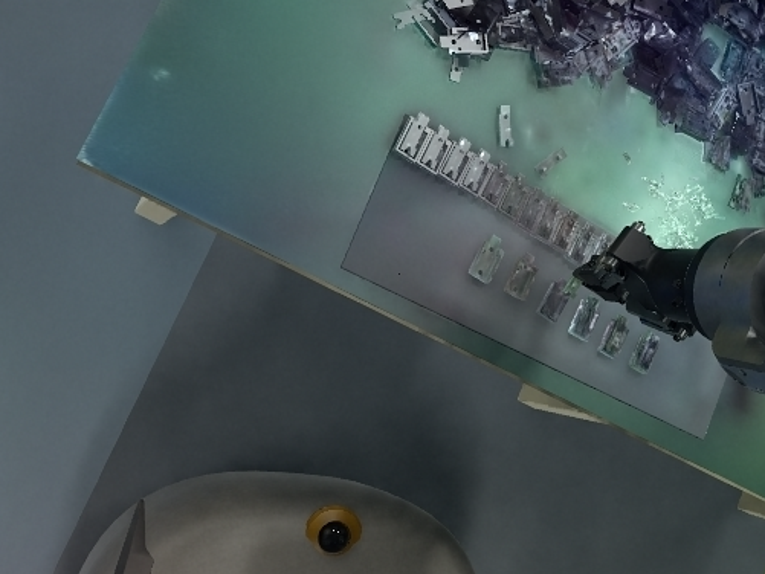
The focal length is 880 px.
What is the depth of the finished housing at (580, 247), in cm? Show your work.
True size ≈ 3.7 cm
Endpoints: (572, 263), (593, 226)
Size in pixels = √((593 − 572)² + (263 − 226)²) = 43 px
Distance from the camera = focal length × true size ÷ size in pixels = 880 × 3.7 ÷ 43 = 75.7 cm
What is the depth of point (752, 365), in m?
0.46
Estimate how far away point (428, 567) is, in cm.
118.4
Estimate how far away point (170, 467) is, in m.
1.28
